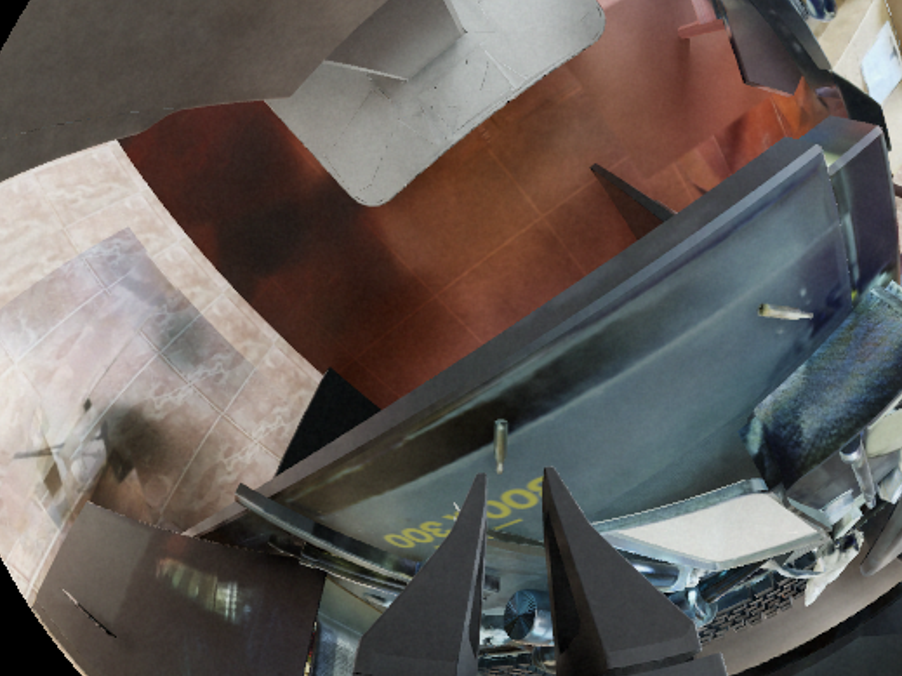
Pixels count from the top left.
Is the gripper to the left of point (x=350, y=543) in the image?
no
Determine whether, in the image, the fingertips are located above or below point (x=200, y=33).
below
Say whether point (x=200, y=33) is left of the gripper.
yes
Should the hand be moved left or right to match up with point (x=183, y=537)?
left
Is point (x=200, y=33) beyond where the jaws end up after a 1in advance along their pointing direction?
yes
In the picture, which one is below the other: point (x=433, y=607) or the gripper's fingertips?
point (x=433, y=607)
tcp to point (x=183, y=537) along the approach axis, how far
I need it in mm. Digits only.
15
